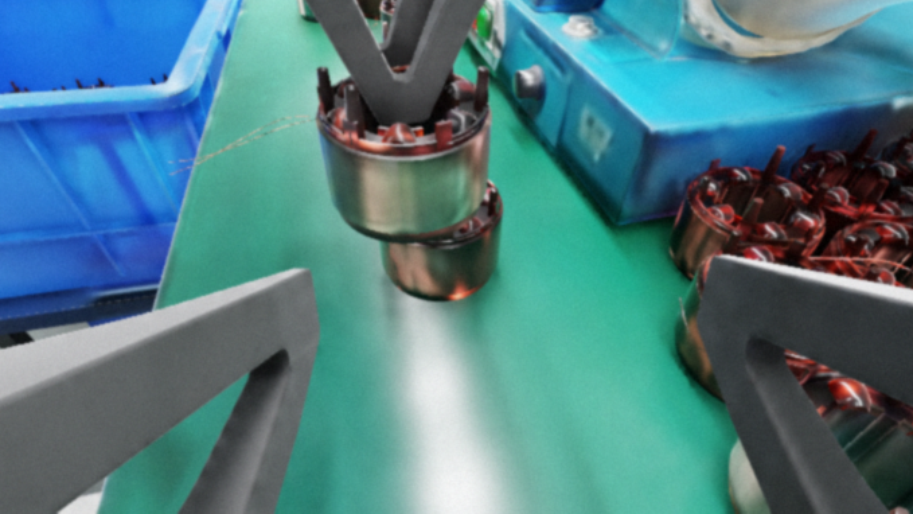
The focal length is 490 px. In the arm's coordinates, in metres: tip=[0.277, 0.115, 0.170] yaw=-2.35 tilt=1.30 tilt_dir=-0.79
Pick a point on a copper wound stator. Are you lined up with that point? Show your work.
Copper wound stator: pixel (383, 186)
Where the gripper would land, going straight down: (487, 488)
Offset right in the image ≈ -0.028 m
Offset up in the image ≈ 0.045 m
Image right, in the arm's axes = (cos(yaw), sin(yaw)) = (cos(-2.35), sin(-2.35)) = (-0.703, -0.711)
Image up, in the arm's axes = (-sin(yaw), cos(yaw)) = (0.711, -0.703)
Move = offset right × image right + offset up × image up = -0.028 × (-0.703, -0.711) + 0.045 × (0.711, -0.703) = (0.052, -0.012) m
New position = tip + move = (0.277, 0.115) + (0.052, -0.012) = (0.329, 0.103) m
Length of the move = √(0.052² + (-0.012)²) = 0.053 m
Lined up (within 0.02 m)? 0.053 ≥ 0.02, so no
